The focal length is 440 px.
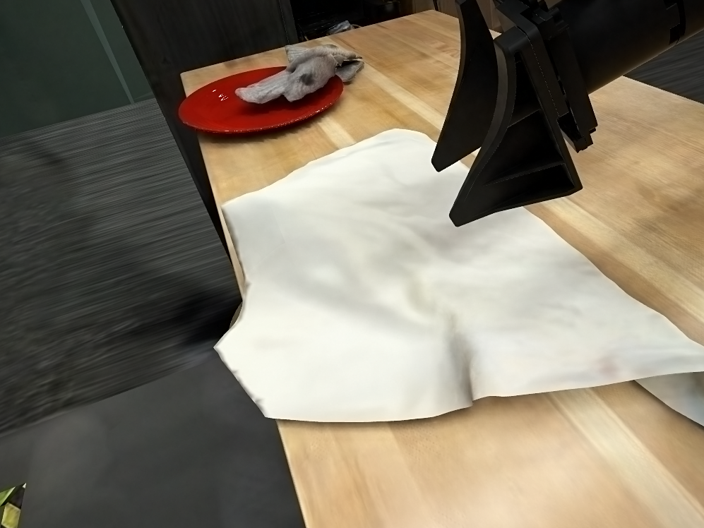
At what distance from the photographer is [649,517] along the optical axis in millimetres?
233

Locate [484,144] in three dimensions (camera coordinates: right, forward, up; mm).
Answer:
(79, 266, 72)

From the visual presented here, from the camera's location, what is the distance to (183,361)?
1.679m

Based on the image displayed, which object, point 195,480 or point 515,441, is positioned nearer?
point 515,441

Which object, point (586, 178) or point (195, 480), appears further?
point (195, 480)

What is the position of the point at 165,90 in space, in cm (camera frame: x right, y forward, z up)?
(-47.8, 113.5, 44.4)

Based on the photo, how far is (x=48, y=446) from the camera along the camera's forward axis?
148.2 centimetres

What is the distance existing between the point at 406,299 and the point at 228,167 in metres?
0.353

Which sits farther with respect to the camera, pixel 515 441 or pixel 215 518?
pixel 215 518

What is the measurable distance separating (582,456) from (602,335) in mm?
75

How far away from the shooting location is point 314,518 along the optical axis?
25.4cm

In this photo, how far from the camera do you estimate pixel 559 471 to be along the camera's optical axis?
25.6 cm

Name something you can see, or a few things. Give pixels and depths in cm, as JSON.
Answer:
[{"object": "grey cloth", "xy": [288, 82], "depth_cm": 69.3}, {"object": "white cloth", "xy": [350, 242], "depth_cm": 37.1}]

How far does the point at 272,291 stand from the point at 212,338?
149.2 cm

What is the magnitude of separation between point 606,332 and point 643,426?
5.8 centimetres

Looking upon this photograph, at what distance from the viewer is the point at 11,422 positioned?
5.176 ft

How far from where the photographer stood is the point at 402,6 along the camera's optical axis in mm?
1436

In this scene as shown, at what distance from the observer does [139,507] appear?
4.223ft
